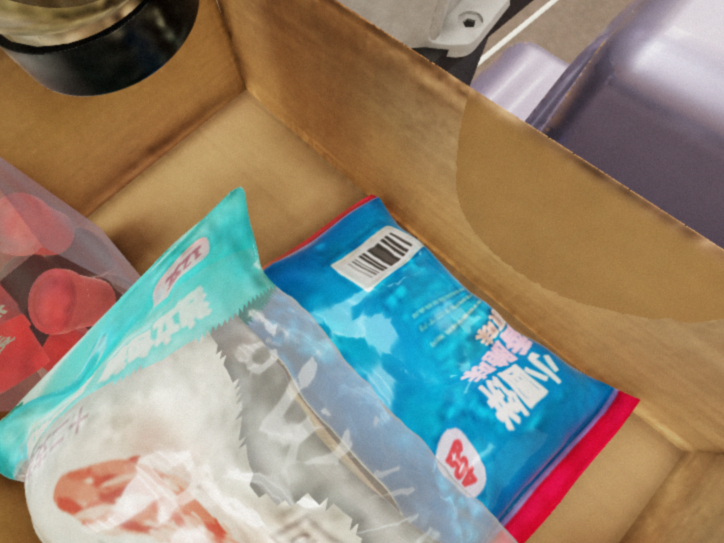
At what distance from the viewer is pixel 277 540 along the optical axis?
0.113m

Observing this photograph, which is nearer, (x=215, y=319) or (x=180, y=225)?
(x=215, y=319)

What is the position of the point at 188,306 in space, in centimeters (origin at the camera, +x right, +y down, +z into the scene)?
(-6.7, 1.3, 14.2)

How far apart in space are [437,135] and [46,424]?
0.207m

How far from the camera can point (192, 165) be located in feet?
0.853

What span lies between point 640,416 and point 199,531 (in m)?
0.217

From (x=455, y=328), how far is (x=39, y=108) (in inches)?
9.34

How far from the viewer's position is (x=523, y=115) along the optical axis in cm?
72.0

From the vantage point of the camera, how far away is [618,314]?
0.595ft

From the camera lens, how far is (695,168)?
0.297m

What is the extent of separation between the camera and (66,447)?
12.5cm

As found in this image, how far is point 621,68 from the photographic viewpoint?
28.1 cm

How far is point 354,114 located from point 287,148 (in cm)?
7.6

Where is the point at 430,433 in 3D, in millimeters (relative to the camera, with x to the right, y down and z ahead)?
(26, 66, 168)

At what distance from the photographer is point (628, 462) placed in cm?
21.6

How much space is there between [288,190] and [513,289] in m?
0.147

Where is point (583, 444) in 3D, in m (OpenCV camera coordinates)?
(0.096, 0.077, 0.194)

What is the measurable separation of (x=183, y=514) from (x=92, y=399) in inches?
2.17

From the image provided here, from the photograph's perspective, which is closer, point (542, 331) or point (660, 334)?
point (660, 334)

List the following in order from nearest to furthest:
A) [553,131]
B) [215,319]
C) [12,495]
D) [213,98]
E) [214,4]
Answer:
[215,319] → [12,495] → [214,4] → [213,98] → [553,131]

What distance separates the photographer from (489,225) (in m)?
0.197

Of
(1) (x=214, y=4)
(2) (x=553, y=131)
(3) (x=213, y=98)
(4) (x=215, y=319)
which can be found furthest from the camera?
(2) (x=553, y=131)

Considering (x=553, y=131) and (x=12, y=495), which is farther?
(x=553, y=131)
